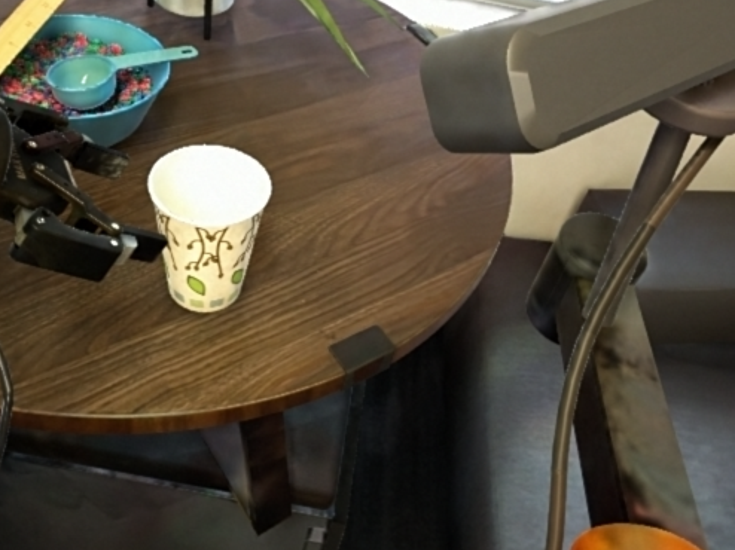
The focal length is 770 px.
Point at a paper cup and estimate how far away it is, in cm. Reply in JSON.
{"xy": [220, 201], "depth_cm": 62.5}
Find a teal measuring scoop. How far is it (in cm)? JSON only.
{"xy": [72, 83], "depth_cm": 74.3}
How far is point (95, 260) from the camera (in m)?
0.47
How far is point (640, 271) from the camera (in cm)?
26.5
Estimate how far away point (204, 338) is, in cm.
59.9
